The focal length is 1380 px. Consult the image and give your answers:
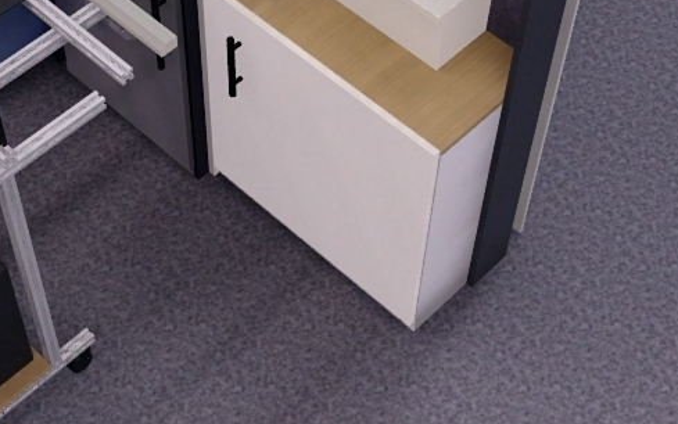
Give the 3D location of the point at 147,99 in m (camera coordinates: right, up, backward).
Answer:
(-0.326, 0.193, -2.333)

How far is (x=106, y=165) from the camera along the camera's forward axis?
2.432m

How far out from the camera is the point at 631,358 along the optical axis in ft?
7.373

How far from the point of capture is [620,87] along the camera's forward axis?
8.449 feet

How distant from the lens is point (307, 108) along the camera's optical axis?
2.034 m

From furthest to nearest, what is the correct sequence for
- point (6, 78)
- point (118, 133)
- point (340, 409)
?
1. point (118, 133)
2. point (340, 409)
3. point (6, 78)

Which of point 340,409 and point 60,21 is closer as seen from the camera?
point 60,21

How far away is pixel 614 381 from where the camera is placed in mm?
2221

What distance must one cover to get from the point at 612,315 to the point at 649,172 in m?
0.312

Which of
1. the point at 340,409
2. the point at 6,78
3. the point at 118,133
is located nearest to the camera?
the point at 6,78

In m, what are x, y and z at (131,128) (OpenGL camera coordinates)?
(-0.377, 0.152, -2.483)

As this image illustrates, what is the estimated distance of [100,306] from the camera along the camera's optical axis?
226.6 cm

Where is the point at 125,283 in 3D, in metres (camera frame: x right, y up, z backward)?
(-0.357, -0.120, -2.293)

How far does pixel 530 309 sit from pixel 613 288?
0.148 m

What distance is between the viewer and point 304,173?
7.118 ft

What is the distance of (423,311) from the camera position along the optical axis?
2233 millimetres

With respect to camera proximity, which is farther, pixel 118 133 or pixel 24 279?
pixel 118 133

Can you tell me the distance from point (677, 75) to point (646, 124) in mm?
138

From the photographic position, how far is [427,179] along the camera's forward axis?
191.0 centimetres

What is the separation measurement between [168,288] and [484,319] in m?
0.525

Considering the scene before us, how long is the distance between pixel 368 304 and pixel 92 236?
0.487 m

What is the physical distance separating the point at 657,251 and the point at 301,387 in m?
0.660
